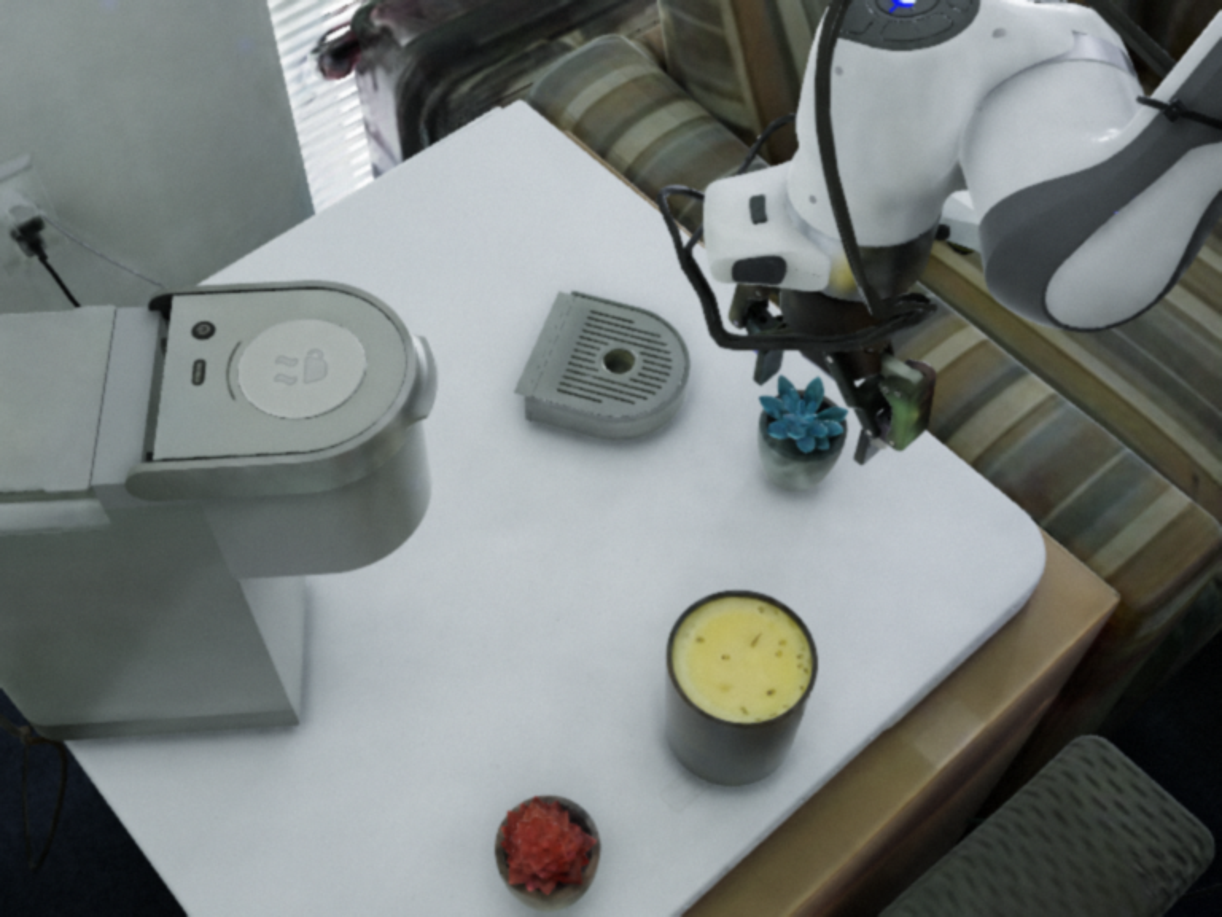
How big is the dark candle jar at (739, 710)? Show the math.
True span ~ 12.5 cm
Opposite edges: (736, 786), (744, 590)
Apparent span = sqrt((744 - 736)**2 + (786 - 590)**2) = 196 px
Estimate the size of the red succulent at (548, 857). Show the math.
True span ~ 6.6 cm
Opposite edges: (548, 794), (548, 912)
Apparent span = 912 - 794 = 118 px
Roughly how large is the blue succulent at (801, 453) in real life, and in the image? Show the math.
True span ~ 7.3 cm
Opposite edges: (800, 491), (804, 390)
Apparent span = sqrt((804 - 800)**2 + (491 - 390)**2) = 101 px
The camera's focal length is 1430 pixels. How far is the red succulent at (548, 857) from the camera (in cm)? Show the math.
Depth = focal length * true span / apparent span = 1430 * 6.6 / 118 = 80.0 cm
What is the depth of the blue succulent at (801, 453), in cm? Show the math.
Depth = focal length * true span / apparent span = 1430 * 7.3 / 101 = 103.4 cm
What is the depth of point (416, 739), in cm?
91.3
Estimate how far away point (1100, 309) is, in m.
0.690
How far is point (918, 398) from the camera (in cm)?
86.8
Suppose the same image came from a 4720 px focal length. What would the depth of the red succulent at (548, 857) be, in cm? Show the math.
Depth = focal length * true span / apparent span = 4720 * 6.6 / 118 = 264.0 cm
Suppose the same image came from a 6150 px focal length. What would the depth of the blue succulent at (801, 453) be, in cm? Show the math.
Depth = focal length * true span / apparent span = 6150 * 7.3 / 101 = 444.5 cm
